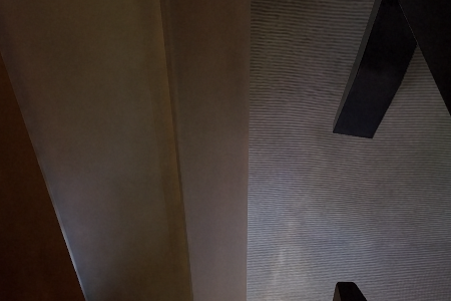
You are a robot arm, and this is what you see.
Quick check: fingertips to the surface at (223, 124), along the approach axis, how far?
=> 3.1 cm
